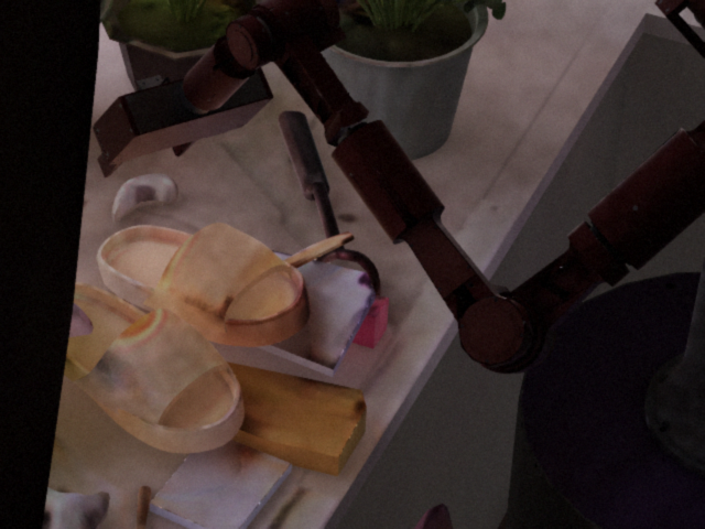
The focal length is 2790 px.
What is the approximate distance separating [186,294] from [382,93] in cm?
41.2

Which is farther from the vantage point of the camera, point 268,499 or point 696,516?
point 696,516

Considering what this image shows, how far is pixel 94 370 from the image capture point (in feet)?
9.307

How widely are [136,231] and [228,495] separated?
0.395m

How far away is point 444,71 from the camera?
3.182 meters

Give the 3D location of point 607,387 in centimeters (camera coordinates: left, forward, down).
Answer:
(-31.2, 341.6, 15.0)

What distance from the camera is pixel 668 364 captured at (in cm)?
343.9

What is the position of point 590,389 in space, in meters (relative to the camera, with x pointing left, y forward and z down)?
(-0.291, 3.412, 0.153)

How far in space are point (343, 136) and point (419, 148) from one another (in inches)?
24.79

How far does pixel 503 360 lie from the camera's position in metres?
2.583

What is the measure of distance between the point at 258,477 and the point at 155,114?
1.260 feet

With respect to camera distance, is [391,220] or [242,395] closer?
[391,220]

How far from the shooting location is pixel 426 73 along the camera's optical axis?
3168 mm

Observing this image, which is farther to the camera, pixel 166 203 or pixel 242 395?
pixel 166 203

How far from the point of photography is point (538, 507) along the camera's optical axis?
10.924 feet

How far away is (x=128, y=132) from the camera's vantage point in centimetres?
274.2

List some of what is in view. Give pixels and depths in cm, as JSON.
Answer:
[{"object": "beige slipper", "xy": [140, 260], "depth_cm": 303.8}]

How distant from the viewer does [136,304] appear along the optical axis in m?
3.002
